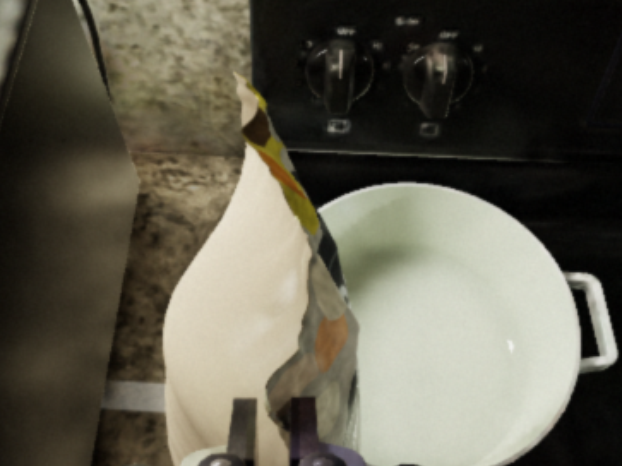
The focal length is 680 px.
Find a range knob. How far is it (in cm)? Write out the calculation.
Position in the image: (436, 89)
Opposite edges: (416, 100), (460, 48)
Size in pixels = √((460 − 416)² + (100 − 48)²) = 68 px
Real size ≈ 4.9 cm
Depth = focal length × real size / size in pixels = 680 × 4.9 / 68 = 49.0 cm
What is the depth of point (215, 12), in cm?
61.4
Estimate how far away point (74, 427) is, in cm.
59.0
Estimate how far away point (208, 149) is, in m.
0.807
